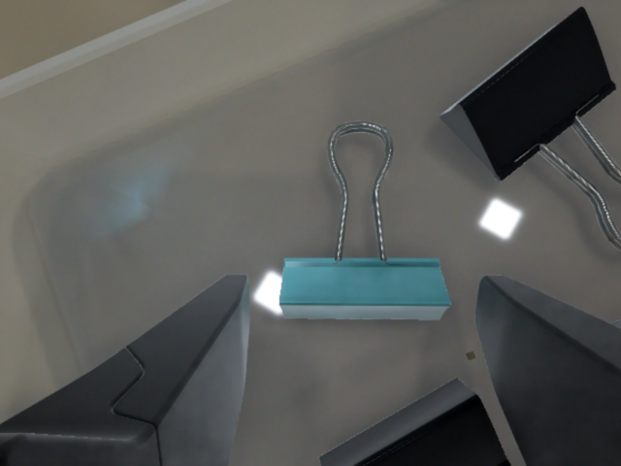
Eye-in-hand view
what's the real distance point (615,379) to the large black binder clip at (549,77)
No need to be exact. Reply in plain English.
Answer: They're about 3 inches apart.
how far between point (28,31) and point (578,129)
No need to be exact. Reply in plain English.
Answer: Roughly 5 inches in a straight line.
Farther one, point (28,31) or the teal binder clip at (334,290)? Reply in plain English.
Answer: Point (28,31), it's more distant.
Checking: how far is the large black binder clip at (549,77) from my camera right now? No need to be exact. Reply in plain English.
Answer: About 5 inches from the camera.
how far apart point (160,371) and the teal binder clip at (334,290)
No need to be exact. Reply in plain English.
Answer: The distance is about 2 inches.
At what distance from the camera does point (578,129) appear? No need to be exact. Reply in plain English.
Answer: That's 5 inches.
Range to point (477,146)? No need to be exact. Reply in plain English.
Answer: 5 inches or so.
